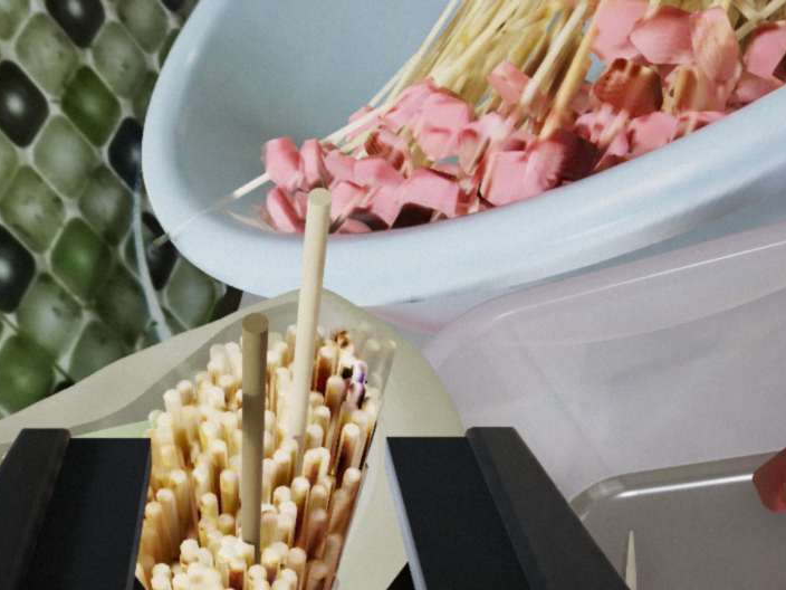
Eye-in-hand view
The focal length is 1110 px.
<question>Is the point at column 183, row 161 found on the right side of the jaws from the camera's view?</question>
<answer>No.</answer>
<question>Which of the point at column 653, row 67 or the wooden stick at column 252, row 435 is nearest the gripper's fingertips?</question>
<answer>wooden stick at column 252, row 435</answer>
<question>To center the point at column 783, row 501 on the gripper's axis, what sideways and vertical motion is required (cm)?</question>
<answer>right by 13.1 / down by 7.8</answer>
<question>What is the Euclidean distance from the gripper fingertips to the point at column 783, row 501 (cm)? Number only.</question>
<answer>21.2</answer>
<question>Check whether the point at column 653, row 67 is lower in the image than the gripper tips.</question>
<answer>No.</answer>
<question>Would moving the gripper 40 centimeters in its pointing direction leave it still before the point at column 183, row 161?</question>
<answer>No.</answer>
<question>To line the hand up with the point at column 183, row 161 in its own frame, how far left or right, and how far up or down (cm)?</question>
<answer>left by 2.3 / down by 2.8</answer>
